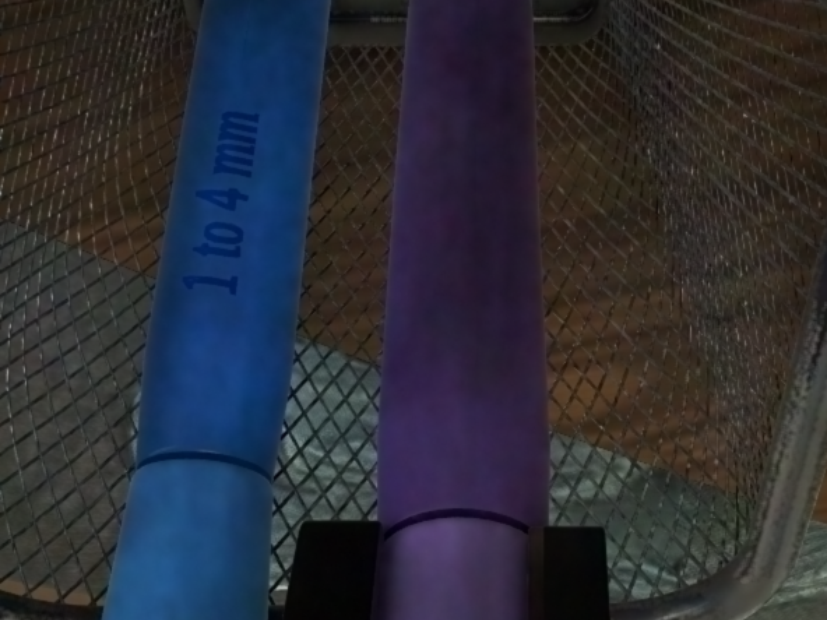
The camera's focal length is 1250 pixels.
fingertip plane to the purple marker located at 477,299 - 2.4 cm
